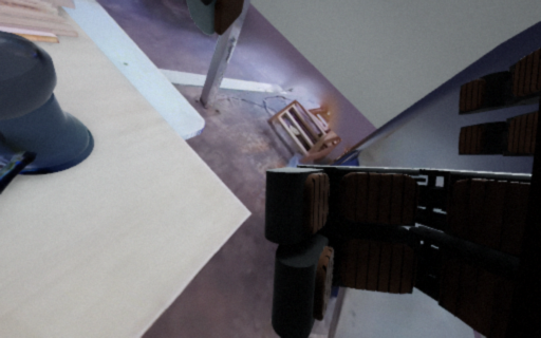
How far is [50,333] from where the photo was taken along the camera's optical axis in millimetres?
199

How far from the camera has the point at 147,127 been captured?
38.2 cm

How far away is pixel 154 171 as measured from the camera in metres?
0.34

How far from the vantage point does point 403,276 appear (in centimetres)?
6.1

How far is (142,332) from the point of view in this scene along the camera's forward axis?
0.23 meters

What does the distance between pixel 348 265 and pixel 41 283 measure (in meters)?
0.35

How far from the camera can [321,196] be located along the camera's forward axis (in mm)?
54

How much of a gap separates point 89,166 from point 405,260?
421 millimetres

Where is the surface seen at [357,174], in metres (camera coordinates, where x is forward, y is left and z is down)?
(0.063, -0.031, 0.002)

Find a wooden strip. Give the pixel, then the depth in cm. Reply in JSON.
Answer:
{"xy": [50, 25], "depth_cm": 36.7}

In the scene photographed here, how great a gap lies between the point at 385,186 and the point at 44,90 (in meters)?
0.35

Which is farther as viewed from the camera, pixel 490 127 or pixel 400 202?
pixel 490 127

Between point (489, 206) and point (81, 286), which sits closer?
point (489, 206)

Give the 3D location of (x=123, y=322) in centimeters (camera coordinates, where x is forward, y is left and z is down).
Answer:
(23.0, 19.3, 20.1)

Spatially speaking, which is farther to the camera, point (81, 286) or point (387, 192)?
point (81, 286)

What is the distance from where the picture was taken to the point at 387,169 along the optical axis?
0.06 meters

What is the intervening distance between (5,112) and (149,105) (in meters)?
0.24

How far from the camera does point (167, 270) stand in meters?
0.28
